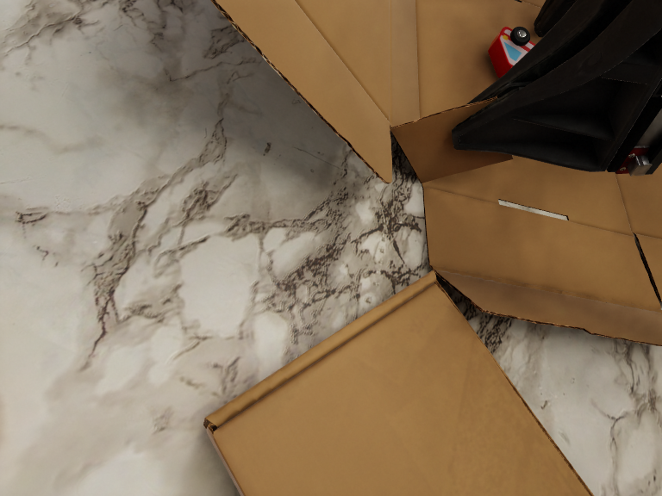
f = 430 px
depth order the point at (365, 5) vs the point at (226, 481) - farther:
the point at (365, 5)
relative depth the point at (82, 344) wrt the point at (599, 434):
-2.3 inches
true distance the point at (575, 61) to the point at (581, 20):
0.8 inches
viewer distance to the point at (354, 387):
7.3 inches
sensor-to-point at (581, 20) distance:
7.5 inches
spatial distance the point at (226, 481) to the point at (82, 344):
3.5 inches
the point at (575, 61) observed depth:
7.4 inches
